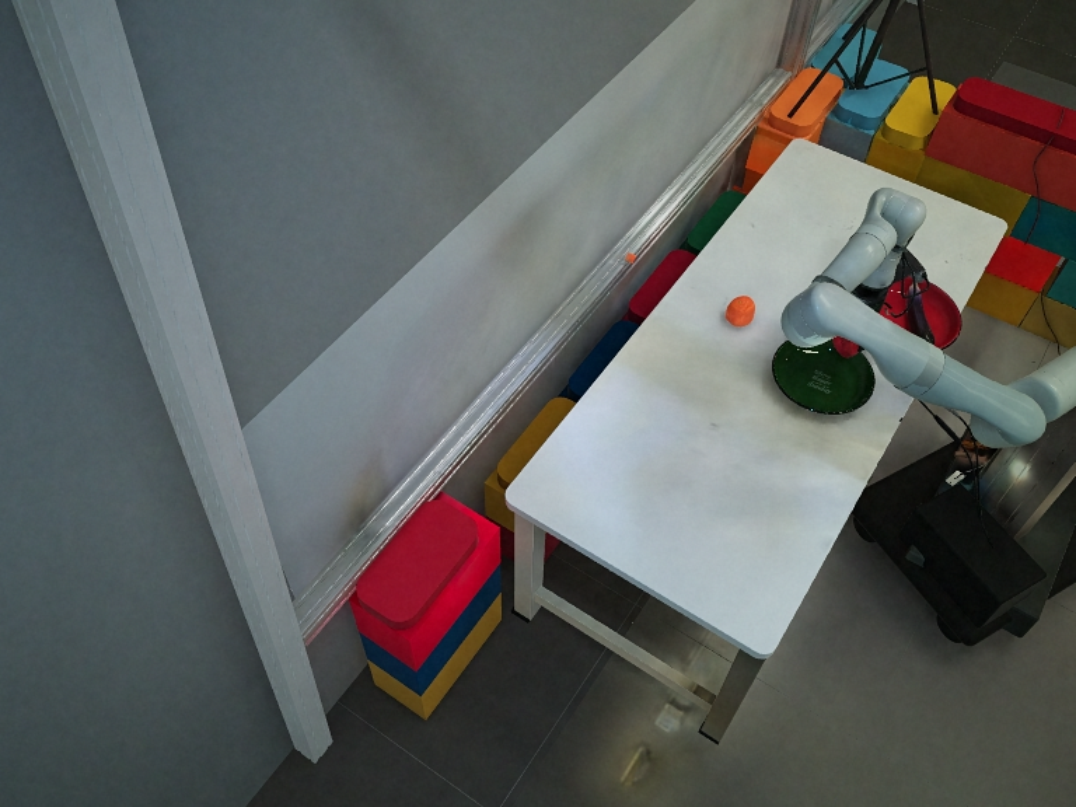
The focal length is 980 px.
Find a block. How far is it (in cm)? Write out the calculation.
Pixel: (402, 624)
Edges: (374, 642), (474, 512)
Size in the image = sqrt((474 - 374)^2 + (642 - 512)^2) = 164 px
True size: about 33.5 cm
Depth = focal length * true size / size in the image = 980 * 33.5 / 164 = 200.2 cm
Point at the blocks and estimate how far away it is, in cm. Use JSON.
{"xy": [387, 683], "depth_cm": 220.9}
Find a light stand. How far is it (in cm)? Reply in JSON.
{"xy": [887, 17], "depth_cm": 267.3}
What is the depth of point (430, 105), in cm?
146.3
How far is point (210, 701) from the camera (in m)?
1.76
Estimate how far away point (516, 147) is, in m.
1.76
